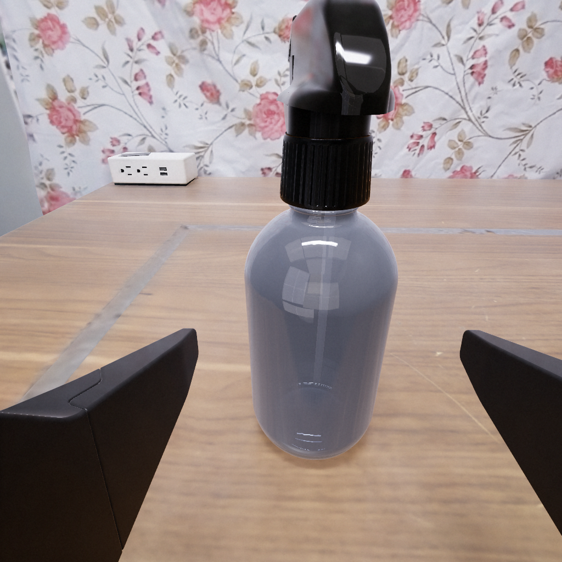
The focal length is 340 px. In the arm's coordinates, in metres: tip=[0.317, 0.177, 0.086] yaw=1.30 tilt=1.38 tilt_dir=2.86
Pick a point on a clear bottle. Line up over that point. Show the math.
Clear bottle: pixel (309, 346)
Where the gripper would land: (315, 486)
Error right in the image ≈ -0.005 m
Error up in the image ≈ 0.006 m
Image right, in the arm's axes = (cos(yaw), sin(yaw)) = (cos(1.30), sin(1.30)) = (0.267, 0.964)
Image up, in the arm's axes = (-sin(yaw), cos(yaw)) = (-0.964, 0.267)
Move = error right · image right + error up · image up = -0.005 · (0.267, 0.964) + 0.006 · (-0.964, 0.267) = (-0.007, -0.003) m
Target = tip + move = (0.317, 0.177) + (-0.007, -0.003) = (0.310, 0.174) m
Length of the move = √((-0.007)² + (-0.003)²) = 0.008 m
Lined up before the move (within 0.02 m)? 0.008 < 0.02, so yes
